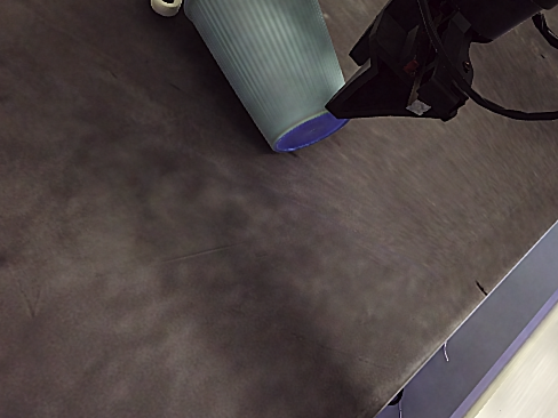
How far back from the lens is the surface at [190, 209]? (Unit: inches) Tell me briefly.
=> About 16.6 inches.
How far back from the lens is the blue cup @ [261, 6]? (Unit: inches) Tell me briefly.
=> About 17.5 inches.
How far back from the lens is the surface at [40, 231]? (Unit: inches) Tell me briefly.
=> About 14.6 inches.
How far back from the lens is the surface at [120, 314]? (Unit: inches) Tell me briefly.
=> About 14.4 inches.
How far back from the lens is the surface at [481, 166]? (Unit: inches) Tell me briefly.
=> About 23.2 inches.
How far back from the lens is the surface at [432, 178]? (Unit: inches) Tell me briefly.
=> About 21.6 inches.
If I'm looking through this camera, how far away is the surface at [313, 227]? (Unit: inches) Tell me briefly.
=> 18.2 inches, roughly.
